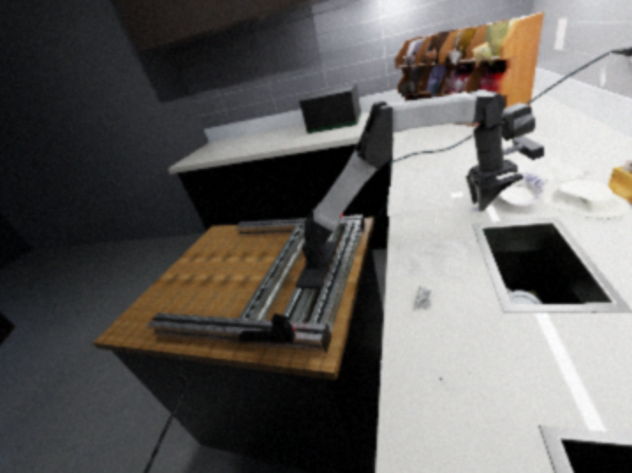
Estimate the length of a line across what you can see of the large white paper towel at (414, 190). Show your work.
Real size ≈ 18.4 cm
Edges: (389, 194), (448, 186)
Apparent size = sqrt((448 - 389)^2 + (194 - 186)^2) = 60 px
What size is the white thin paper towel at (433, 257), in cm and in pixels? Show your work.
Real size ≈ 15.8 cm
Edges: (396, 257), (469, 257)
Apparent size = 469 - 396 = 73 px
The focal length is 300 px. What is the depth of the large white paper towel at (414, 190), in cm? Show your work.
Distance = focal length * real size / apparent size = 300 * 18.4 / 60 = 92.0 cm
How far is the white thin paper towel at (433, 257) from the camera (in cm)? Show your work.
Distance = focal length * real size / apparent size = 300 * 15.8 / 73 = 64.9 cm
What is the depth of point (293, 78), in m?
2.055
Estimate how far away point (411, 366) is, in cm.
49.0
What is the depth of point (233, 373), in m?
0.780
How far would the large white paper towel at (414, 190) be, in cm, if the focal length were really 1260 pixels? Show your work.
Distance = focal length * real size / apparent size = 1260 * 18.4 / 60 = 386.4 cm
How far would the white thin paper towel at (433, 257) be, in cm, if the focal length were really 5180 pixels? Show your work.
Distance = focal length * real size / apparent size = 5180 * 15.8 / 73 = 1121.2 cm
